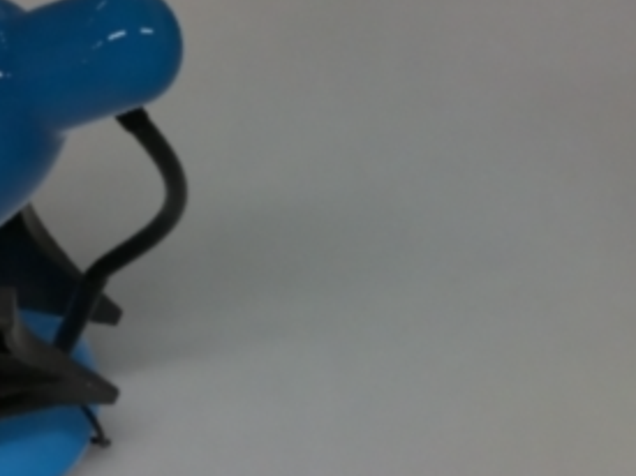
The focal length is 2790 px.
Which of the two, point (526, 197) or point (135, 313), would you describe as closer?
point (135, 313)

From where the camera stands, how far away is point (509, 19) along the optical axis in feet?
5.499

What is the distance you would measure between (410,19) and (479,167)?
0.362 feet

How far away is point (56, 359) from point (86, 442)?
4.23 inches

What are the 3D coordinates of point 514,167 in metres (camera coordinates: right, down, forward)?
(0.113, -0.041, 1.609)

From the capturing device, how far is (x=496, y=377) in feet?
4.976

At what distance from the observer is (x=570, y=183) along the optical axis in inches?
63.50

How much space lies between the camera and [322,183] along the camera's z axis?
1.563 meters

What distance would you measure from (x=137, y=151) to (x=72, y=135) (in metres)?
0.037

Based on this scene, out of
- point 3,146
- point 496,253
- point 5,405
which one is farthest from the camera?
point 496,253

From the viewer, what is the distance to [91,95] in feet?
3.684

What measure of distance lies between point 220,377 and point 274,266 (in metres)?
0.083

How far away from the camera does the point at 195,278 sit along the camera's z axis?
1.500 m

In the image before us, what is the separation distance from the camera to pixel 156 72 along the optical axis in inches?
44.09

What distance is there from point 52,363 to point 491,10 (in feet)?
1.568

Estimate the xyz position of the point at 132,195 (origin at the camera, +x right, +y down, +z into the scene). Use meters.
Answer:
(-0.101, -0.023, 1.522)

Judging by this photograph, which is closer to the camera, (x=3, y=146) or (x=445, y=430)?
(x=3, y=146)

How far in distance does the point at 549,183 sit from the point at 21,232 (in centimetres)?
40.2

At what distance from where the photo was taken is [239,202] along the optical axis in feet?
5.049

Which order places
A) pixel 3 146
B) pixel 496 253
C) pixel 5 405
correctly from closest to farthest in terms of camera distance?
1. pixel 3 146
2. pixel 5 405
3. pixel 496 253

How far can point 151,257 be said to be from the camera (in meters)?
1.501

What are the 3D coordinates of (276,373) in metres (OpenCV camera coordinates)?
(-0.022, 0.072, 1.479)
